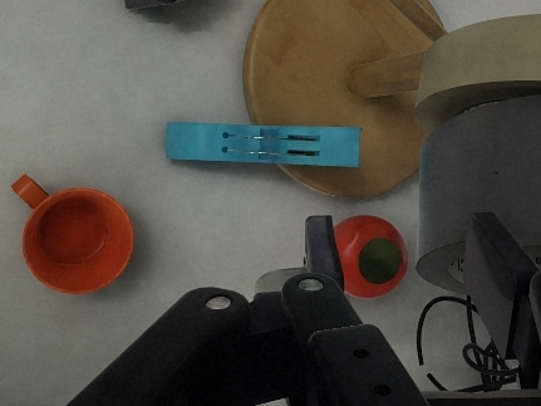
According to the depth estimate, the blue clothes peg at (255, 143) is 0.382 meters from the camera.
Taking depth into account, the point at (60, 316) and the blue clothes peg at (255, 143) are 0.156 meters apart.
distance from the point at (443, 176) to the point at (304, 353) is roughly 0.136 meters
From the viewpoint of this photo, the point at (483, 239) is 0.155 meters away.
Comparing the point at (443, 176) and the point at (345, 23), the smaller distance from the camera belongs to the point at (443, 176).
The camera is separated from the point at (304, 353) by 0.110 meters.
